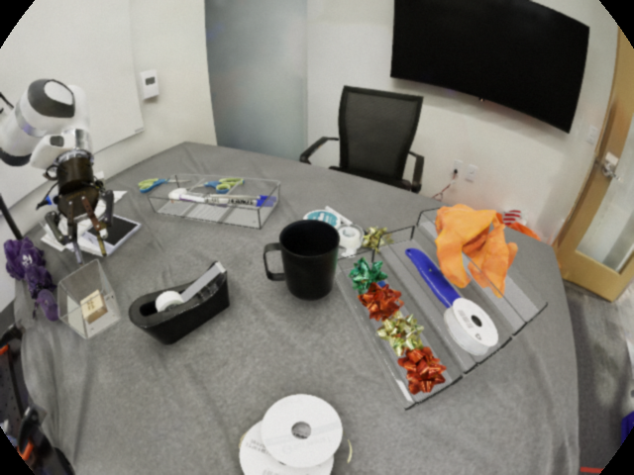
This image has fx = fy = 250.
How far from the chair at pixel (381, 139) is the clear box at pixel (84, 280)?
Just about 137.8 centimeters.
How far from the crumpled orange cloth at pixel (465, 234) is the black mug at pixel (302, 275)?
Just about 23.9 centimeters.
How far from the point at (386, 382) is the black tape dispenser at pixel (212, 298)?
Just about 26.4 centimeters.
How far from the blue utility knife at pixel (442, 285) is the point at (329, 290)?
Just about 17.1 centimeters.
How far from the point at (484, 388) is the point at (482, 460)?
Just about 10.6 centimeters.
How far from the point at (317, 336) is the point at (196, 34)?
Just about 134.8 centimeters.
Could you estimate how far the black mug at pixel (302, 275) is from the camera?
That's 33.7 centimeters.
